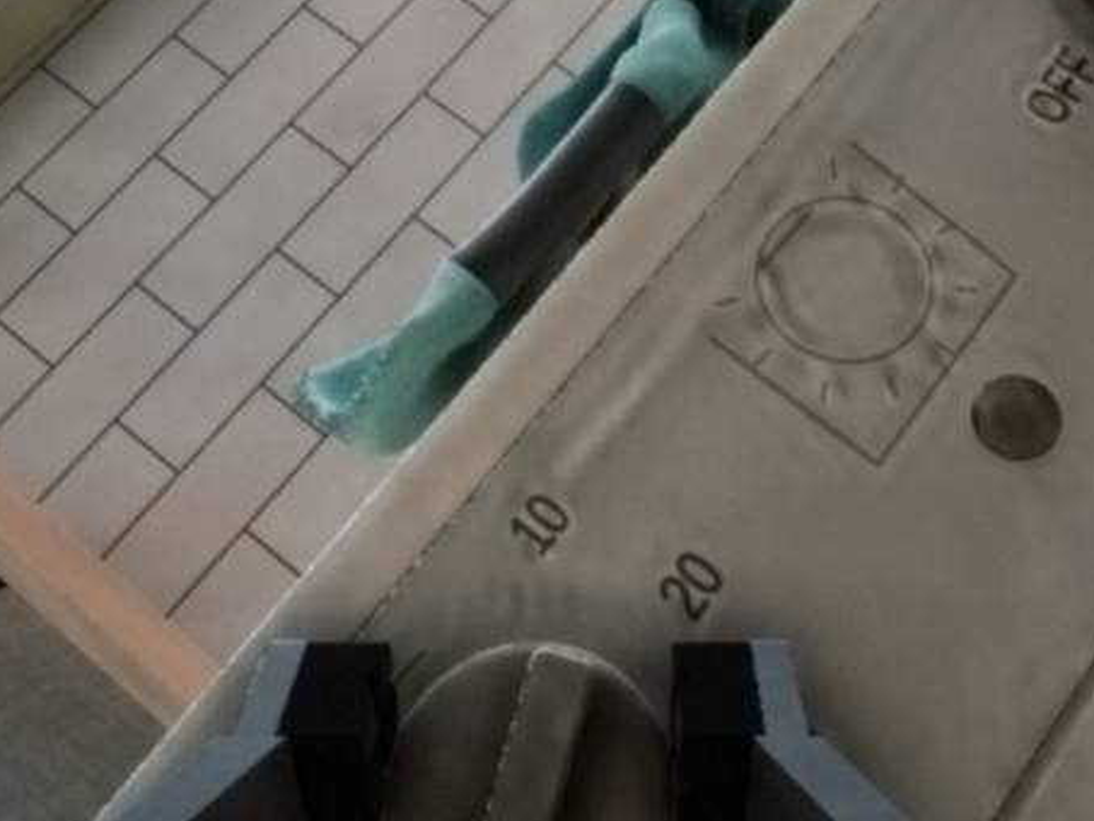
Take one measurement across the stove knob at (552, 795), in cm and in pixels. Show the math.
Physical size ≈ 3.6 cm
Edges: (383, 795), (673, 795)
Apparent size = 673 − 383 = 290 px
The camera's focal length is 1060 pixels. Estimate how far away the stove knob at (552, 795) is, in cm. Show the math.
Distance = focal length × physical size ÷ apparent size = 1060 × 3.6 ÷ 290 = 13.2 cm
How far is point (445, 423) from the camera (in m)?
0.156
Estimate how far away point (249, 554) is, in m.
0.418
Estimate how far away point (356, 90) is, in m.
0.473
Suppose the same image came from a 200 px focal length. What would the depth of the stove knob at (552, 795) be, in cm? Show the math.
Distance = focal length × physical size ÷ apparent size = 200 × 3.6 ÷ 290 = 2.5 cm
